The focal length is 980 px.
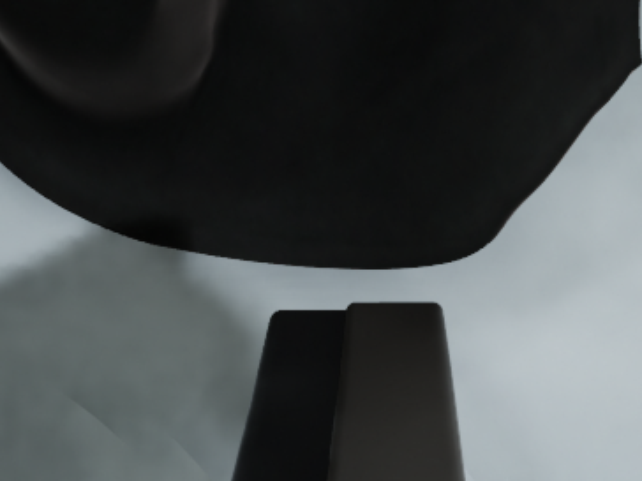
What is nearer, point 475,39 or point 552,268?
point 475,39

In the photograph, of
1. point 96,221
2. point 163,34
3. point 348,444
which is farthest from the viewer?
point 96,221

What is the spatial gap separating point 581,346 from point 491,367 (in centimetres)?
1.9

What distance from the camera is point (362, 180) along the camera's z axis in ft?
0.428

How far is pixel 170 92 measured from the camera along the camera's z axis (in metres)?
0.121

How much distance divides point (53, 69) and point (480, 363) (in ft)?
0.304

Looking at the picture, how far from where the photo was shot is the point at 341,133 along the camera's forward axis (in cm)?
13.1

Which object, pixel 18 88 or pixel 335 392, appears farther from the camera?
pixel 18 88

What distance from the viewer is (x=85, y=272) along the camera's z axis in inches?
5.06

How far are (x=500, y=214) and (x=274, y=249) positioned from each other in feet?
0.106

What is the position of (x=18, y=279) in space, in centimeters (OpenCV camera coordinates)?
(-3.8, 0.5, 12.5)

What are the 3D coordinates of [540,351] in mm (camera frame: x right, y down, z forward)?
(39, 20, 174)

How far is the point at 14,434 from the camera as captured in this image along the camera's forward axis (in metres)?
0.130

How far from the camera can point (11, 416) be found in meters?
0.130

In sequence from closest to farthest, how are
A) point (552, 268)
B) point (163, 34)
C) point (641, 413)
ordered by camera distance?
point (163, 34)
point (552, 268)
point (641, 413)

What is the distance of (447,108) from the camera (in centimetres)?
12.3

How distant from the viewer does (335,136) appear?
0.430 feet

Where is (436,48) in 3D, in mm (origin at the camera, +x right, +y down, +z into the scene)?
(15, -25, 124)

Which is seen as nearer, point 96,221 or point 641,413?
point 96,221

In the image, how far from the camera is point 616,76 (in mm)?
116

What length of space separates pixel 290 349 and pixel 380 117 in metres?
0.068

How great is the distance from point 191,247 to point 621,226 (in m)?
0.083
